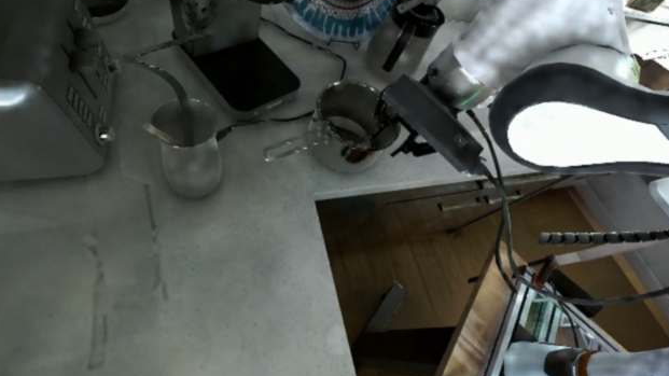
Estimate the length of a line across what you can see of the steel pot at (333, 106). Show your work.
True size ≈ 15.0 cm
Edge pixels: (312, 115), (366, 168)
Apparent size = √((366 − 312)² + (168 − 115)²) = 76 px
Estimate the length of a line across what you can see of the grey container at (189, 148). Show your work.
True size ≈ 7.9 cm
Edge pixels: (162, 157), (216, 140)
Apparent size = √((216 − 162)² + (157 − 140)²) = 57 px
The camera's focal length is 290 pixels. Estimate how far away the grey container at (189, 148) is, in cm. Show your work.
Depth = focal length × true size / apparent size = 290 × 7.9 / 57 = 40.2 cm
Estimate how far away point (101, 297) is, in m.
0.384
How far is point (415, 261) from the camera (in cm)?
153.8
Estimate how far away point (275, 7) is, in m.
0.829
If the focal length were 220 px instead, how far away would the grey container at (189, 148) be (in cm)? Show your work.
Depth = focal length × true size / apparent size = 220 × 7.9 / 57 = 30.5 cm
